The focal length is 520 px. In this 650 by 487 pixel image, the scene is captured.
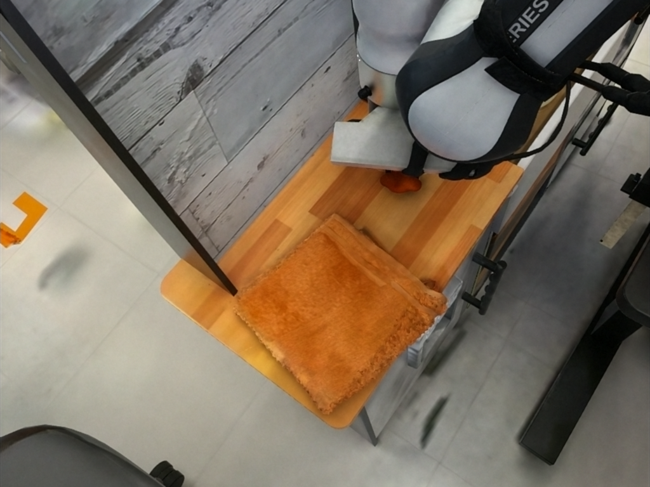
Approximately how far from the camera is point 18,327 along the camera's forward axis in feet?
4.280

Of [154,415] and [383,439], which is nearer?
[383,439]

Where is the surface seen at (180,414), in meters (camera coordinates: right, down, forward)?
(-0.321, 0.380, 1.151)

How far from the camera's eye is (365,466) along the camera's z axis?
1.054 meters

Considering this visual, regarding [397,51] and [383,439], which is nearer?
[397,51]

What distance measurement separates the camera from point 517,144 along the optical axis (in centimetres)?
35.0

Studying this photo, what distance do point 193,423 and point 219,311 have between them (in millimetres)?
624

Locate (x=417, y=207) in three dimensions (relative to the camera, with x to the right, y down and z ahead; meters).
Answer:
(0.117, -0.045, 0.654)

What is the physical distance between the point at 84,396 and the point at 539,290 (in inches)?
42.26

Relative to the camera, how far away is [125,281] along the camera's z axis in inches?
52.14

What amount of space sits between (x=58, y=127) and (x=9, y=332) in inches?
26.06

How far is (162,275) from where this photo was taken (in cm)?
131.8

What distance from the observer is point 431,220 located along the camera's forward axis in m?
0.643

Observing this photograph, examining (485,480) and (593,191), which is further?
(593,191)

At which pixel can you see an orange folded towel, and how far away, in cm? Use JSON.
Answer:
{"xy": [329, 333], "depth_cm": 57.7}

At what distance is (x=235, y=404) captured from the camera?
1.146 m

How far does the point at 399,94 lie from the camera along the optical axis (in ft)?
1.197

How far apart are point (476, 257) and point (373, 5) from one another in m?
0.475
